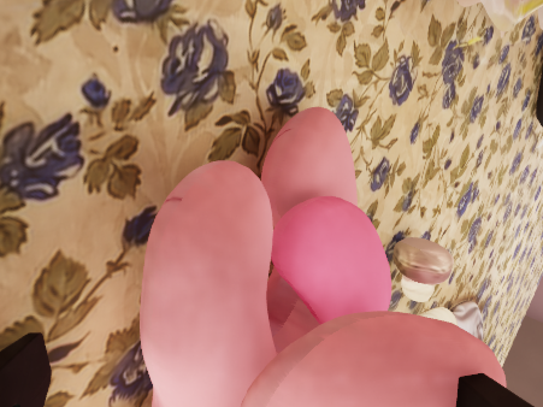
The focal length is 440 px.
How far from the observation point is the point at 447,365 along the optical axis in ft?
0.273

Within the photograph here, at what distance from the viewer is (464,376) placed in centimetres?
8.4

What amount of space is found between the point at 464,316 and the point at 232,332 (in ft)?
1.363

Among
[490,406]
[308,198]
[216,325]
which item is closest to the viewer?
[490,406]

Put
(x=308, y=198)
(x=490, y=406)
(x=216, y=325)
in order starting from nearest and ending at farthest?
1. (x=490, y=406)
2. (x=216, y=325)
3. (x=308, y=198)

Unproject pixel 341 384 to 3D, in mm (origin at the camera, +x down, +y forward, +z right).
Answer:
(32, 79, 12)

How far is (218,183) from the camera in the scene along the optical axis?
3.83 inches

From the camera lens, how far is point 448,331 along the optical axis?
0.085 m

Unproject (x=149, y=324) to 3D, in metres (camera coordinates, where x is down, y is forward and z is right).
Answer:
(0.028, 0.102, -0.029)

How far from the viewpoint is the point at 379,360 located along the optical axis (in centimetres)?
8.0

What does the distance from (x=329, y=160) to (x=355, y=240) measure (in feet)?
0.089

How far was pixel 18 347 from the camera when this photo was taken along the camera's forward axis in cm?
8.8

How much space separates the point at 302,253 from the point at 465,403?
0.064m

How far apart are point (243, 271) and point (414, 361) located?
3.8cm

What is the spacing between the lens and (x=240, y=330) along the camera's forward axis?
10.8 cm

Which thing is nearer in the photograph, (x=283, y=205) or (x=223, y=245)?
(x=223, y=245)

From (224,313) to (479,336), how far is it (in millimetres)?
503

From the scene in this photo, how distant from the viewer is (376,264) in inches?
5.93

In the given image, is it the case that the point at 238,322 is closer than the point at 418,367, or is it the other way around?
the point at 418,367

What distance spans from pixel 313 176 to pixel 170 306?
68mm

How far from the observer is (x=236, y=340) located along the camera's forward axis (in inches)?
4.30

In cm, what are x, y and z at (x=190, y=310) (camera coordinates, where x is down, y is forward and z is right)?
(2.3, 9.5, -1.7)

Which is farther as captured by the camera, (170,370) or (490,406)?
(170,370)
